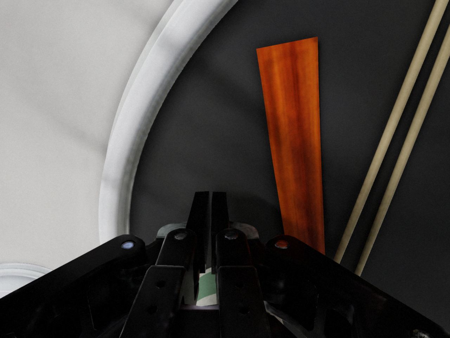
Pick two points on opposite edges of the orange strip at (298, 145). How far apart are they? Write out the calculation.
True size: about 2.7 cm
Endpoints: (270, 147), (320, 145)
Apparent size = sqrt((320 - 270)^2 + (147 - 145)^2) = 50 px
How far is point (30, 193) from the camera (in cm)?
20.8
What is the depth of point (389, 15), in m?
0.140
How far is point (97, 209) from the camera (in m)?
0.216
